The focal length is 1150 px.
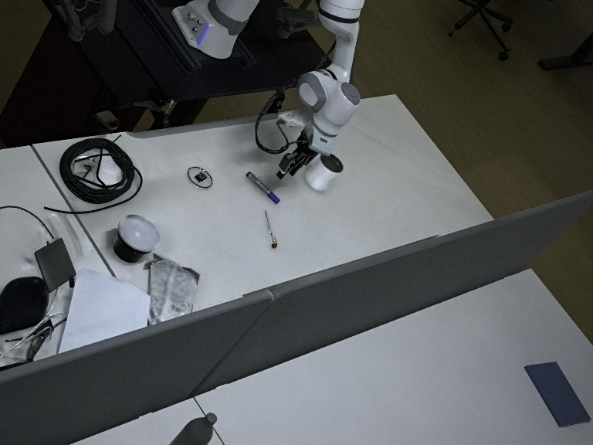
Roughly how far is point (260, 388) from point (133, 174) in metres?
0.701

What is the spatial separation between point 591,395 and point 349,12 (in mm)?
1472

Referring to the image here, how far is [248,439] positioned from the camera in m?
2.753

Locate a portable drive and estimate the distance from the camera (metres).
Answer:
(55, 259), 2.788 metres

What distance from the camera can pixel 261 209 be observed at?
3.346 metres

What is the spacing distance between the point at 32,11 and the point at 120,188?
70.25 inches

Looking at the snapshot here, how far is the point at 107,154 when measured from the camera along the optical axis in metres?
3.087

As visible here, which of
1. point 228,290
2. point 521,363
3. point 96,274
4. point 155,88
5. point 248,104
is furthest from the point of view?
point 248,104

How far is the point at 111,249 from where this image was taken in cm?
292.2

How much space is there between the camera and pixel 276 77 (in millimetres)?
3682

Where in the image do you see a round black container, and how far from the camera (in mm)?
(143, 233), 2893 mm

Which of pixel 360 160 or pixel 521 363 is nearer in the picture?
pixel 521 363

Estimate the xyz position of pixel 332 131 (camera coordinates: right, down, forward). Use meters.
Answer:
(0.099, -0.251, 3.177)

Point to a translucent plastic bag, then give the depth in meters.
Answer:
[180, 283], 2.937 meters

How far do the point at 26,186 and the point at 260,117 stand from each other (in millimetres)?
726

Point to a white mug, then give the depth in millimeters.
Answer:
[319, 174], 3508 millimeters

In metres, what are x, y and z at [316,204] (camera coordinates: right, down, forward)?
(0.063, -0.055, 3.506)

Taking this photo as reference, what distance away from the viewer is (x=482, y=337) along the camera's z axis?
11.523ft

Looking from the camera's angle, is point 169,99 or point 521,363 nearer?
point 169,99

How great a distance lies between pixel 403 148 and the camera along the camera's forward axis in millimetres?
3979

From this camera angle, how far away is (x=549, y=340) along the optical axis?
369.3 cm
